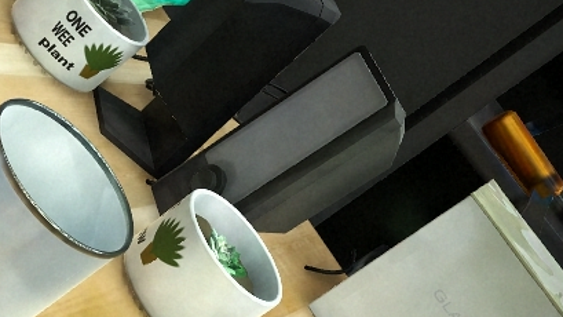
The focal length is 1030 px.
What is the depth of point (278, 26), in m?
0.65
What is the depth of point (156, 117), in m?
0.74
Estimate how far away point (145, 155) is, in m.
0.71
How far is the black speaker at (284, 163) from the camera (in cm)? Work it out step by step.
Physical size ~ 7.7 cm
Opposite edges: (252, 115), (317, 213)
Apparent size = sqrt((317 - 252)**2 + (213 - 115)**2) = 118 px
Distance from the camera = focal length * physical size / apparent size = 1030 * 7.7 / 118 = 67.2 cm
